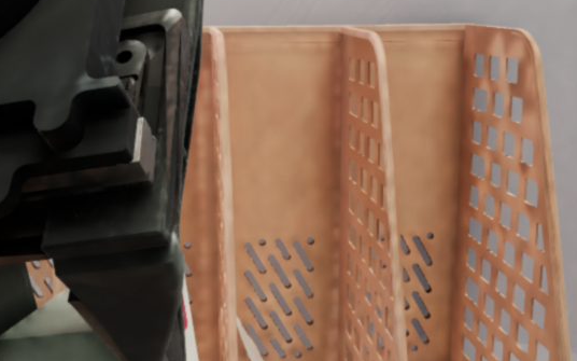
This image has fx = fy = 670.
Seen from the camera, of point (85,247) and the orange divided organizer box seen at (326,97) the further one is the orange divided organizer box seen at (326,97).
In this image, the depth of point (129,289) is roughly 0.115m.
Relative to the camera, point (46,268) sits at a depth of 0.428m.
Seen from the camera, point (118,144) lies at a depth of 0.098m.
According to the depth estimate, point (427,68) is 0.435m from the camera.
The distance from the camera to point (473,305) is 0.444m.
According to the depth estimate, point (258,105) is 0.423m from the camera.
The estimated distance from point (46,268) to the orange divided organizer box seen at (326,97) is 0.212m.
